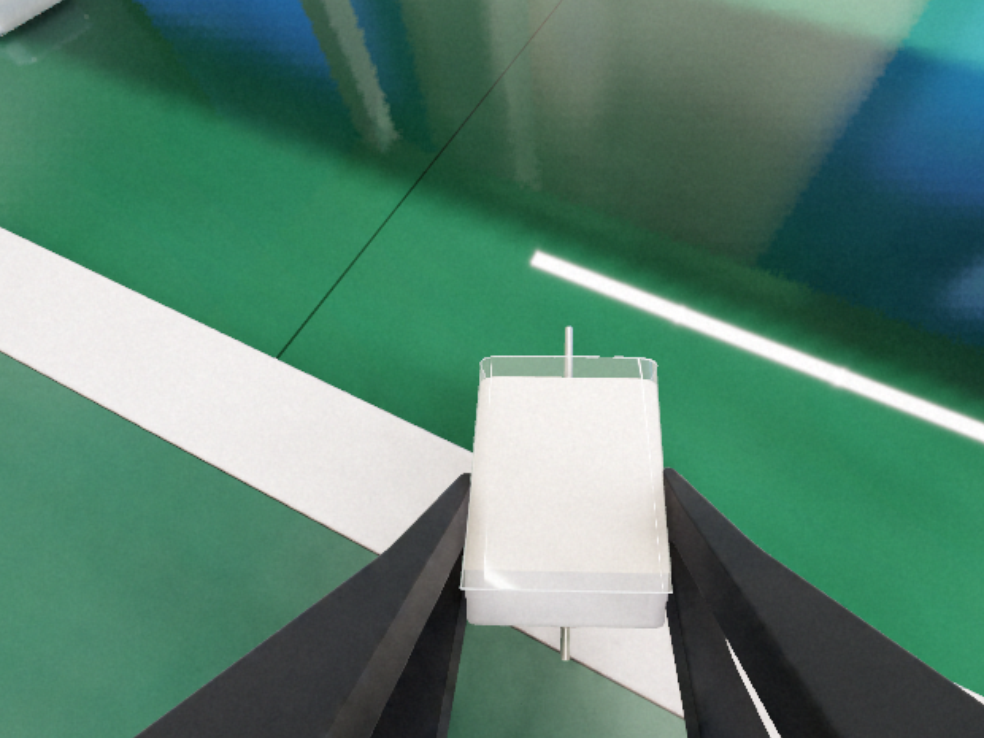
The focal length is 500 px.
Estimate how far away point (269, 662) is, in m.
0.053
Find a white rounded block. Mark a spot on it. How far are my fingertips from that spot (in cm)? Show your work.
Where the fingertips would meet: at (566, 494), depth ≈ 11.0 cm
White rounded block: at (568, 478), depth ≈ 9.9 cm
Forward = object depth - fingertip depth = 9.9 - 11.0 = -1.1 cm
Right of the fingertips ≈ 0.0 cm
Down from the fingertips ≈ -0.6 cm
Distance = √(forward² + right² + down²) = √((-1.1)² + 0.0² + (-0.6)²) = 1.3 cm
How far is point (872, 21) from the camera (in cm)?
28.3
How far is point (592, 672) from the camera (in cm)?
14.5
